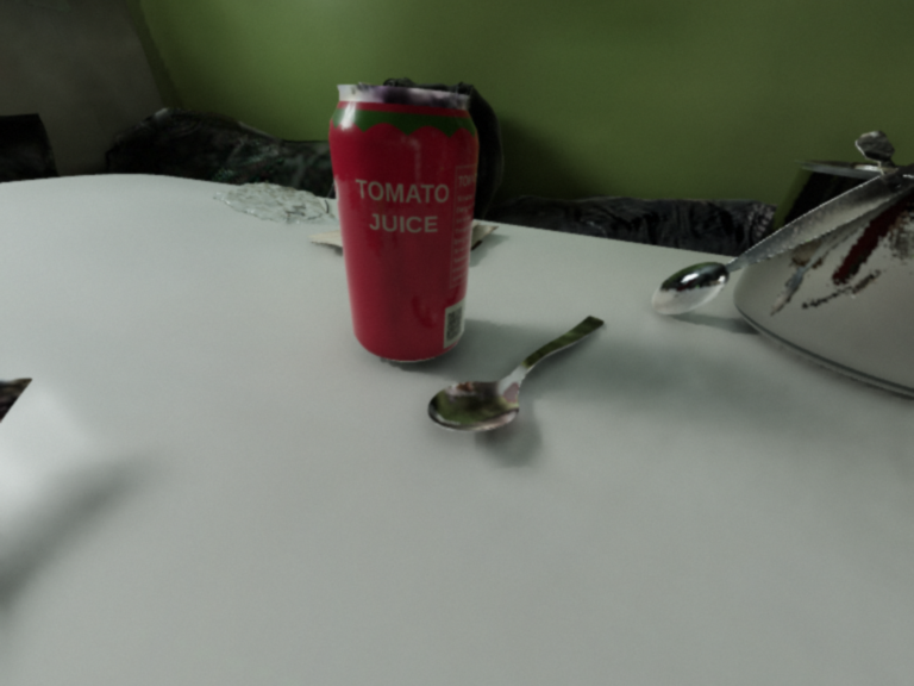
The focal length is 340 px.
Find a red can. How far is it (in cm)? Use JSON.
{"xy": [419, 237], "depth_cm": 14.5}
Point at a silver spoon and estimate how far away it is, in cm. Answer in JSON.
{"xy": [693, 281], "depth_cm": 23.2}
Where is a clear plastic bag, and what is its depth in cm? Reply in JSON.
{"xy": [251, 199], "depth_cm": 42.8}
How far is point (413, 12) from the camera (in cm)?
84.9
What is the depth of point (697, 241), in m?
0.720
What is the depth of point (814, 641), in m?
0.094
